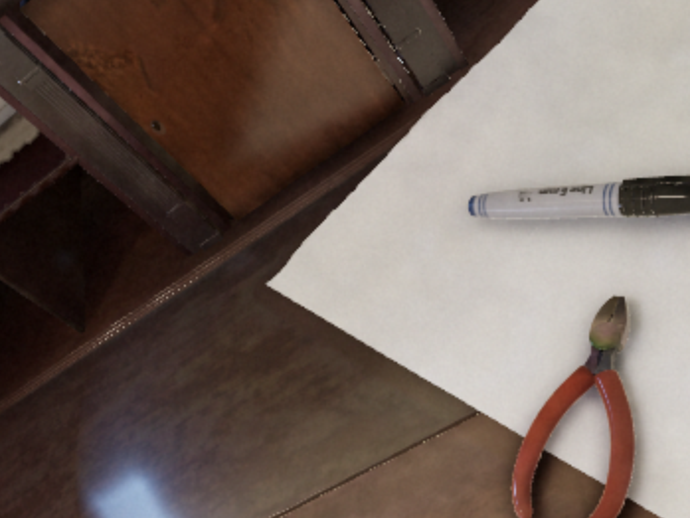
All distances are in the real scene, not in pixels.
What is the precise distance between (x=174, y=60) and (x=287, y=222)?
0.476 feet

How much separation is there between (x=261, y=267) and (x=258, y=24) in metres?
0.17

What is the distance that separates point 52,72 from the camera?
1.570ft

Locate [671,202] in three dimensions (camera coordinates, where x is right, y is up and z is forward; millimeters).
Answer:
(156, 26, 407)

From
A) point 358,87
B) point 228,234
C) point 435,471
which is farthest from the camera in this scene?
point 228,234

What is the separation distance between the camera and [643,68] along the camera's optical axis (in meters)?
0.49

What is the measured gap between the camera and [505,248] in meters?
0.46

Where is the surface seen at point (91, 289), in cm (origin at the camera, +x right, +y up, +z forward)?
(-22.2, -2.6, 65.9)

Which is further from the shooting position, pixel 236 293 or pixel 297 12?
pixel 236 293

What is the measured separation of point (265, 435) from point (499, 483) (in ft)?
0.49

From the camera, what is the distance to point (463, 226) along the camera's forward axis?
1.601 ft

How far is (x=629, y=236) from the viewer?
42.8 cm

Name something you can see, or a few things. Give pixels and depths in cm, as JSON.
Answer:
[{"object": "pen", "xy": [592, 200], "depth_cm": 43.0}]

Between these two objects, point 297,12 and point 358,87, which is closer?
point 297,12

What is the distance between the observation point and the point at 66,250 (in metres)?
0.68

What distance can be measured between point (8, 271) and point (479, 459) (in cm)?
38.5

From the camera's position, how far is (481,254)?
0.47 meters

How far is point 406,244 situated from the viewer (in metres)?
0.50
